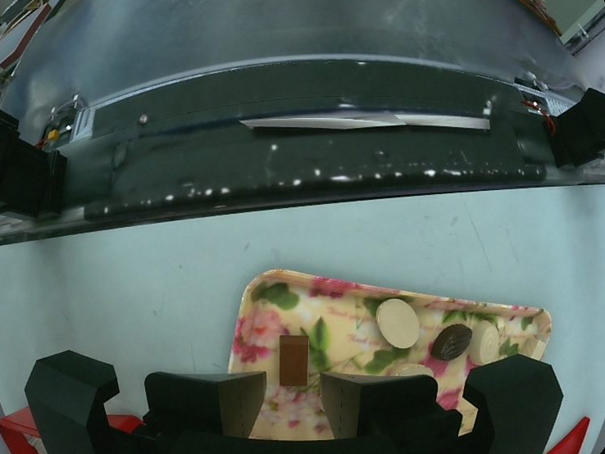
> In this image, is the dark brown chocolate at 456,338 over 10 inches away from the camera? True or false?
false
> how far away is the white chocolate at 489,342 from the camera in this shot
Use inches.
roughly 6.4 inches
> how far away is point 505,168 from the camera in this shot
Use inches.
roughly 7.9 inches
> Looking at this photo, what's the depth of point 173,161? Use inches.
roughly 7.5 inches
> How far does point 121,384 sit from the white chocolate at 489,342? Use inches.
roughly 12.6 inches
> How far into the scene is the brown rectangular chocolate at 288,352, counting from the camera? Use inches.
roughly 6.2 inches
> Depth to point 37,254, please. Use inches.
roughly 7.0 inches
